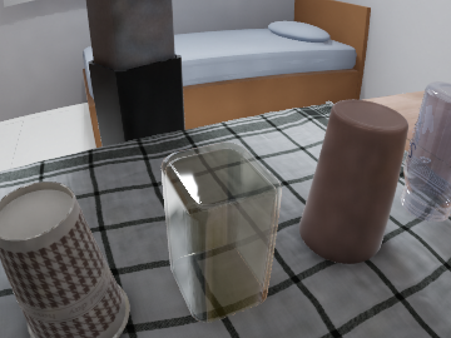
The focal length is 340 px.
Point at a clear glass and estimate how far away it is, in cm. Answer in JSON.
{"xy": [236, 254], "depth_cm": 17.9}
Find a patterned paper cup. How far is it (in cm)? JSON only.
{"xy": [43, 242], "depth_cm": 14.6}
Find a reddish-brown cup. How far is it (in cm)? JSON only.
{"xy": [361, 202], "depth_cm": 21.4}
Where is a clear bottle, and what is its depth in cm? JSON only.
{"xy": [437, 179], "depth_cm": 23.9}
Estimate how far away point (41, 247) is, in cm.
14.6
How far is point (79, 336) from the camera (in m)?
0.178
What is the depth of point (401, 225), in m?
0.270
